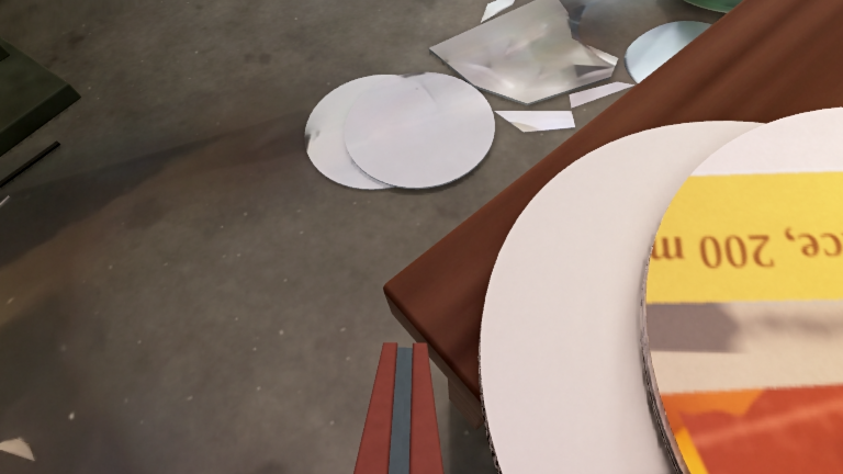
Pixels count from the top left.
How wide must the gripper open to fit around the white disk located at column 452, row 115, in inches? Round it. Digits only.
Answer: 8
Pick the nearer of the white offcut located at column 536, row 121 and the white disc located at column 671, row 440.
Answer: white disc
